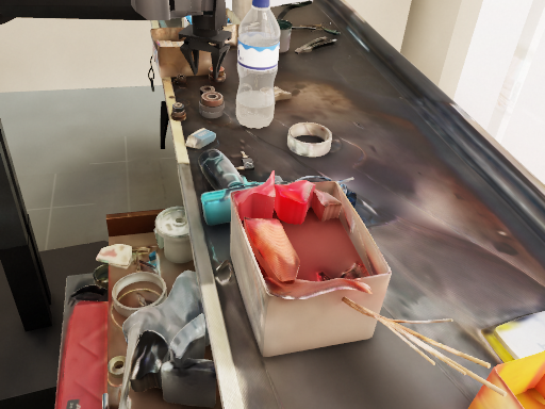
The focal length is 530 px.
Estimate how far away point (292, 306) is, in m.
0.609
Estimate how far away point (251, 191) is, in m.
0.712
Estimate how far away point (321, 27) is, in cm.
162.3
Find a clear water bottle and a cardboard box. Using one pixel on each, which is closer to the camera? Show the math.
Clear water bottle: pixel (259, 95), depth ≈ 106.0 cm
Cardboard box: pixel (297, 309), depth ≈ 61.5 cm
Depths: 61.5 < 106.0
Closer: cardboard box
